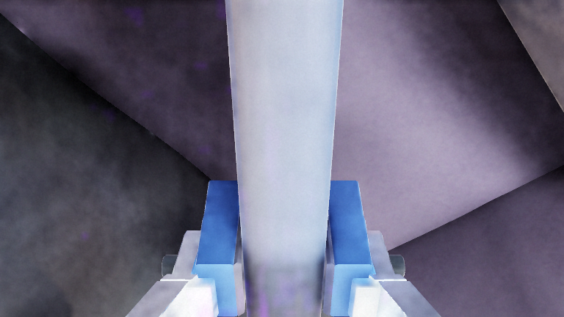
Input: Tell me the distance from the viewpoint to the surface at column 264, row 124. Answer in mm. Tell me briefly.
Output: Depth: 96 mm.
Input: For the log: distance between the surface at column 378, row 287 and the surface at column 164, row 36 (mm)? Tell me briefly.
Output: Somewhere around 193 mm.
Input: Compute the depth of the surface at column 9, row 85 in camera coordinates. Answer in mm. Tell me briefly.
Output: I'd estimate 232 mm.
Input: How far does the camera sit from the surface at column 378, row 287 (mm)? Tell me briefly.
Output: Depth: 116 mm.
Input: Calculate the distance from the surface at column 42, row 113 to the surface at column 264, row 124. Answer in mm. Tell me briefly.
Output: Roughly 184 mm.
